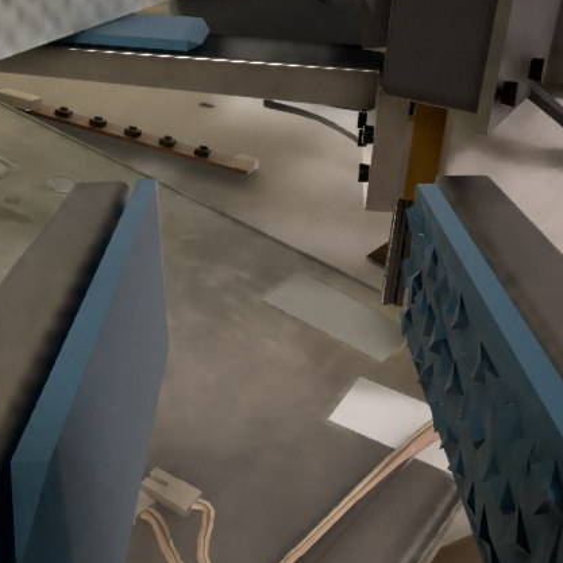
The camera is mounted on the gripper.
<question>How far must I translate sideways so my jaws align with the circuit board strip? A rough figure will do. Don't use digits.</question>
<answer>left ten centimetres</answer>
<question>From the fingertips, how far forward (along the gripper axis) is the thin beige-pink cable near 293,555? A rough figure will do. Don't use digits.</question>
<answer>six centimetres</answer>
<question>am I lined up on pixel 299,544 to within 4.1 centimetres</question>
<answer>no</answer>
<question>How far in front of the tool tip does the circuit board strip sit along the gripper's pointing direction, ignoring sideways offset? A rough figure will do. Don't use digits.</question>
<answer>twenty-seven centimetres</answer>
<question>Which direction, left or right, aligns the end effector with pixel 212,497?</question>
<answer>left</answer>
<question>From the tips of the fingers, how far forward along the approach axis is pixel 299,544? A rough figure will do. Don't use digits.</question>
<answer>six centimetres</answer>
